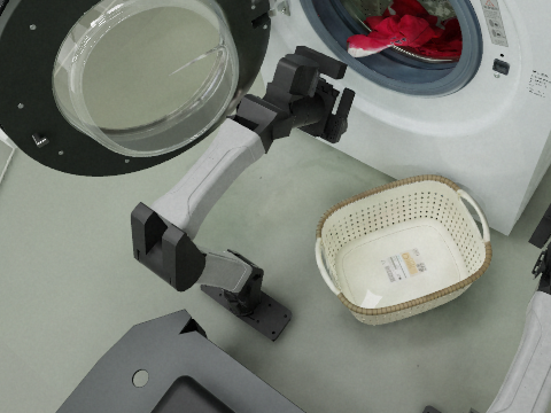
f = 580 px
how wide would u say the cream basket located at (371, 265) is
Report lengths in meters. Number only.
0.32
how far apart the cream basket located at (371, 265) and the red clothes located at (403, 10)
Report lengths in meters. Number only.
0.54
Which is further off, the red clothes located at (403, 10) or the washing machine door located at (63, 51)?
red clothes
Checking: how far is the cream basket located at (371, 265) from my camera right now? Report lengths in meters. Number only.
1.21
